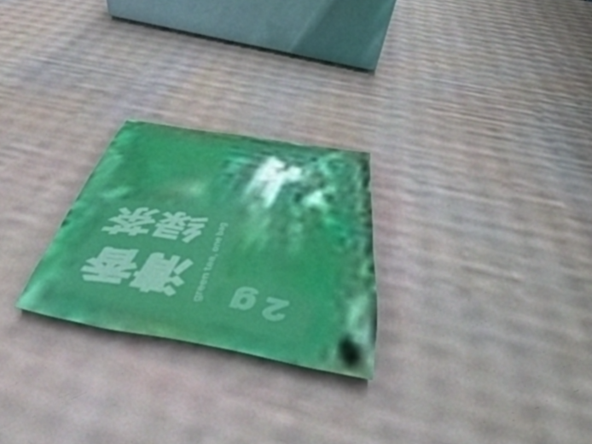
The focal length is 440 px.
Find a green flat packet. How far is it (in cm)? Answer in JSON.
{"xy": [264, 227], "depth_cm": 14.0}
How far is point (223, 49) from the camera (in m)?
0.243
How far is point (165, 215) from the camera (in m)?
0.142
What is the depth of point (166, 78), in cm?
21.8
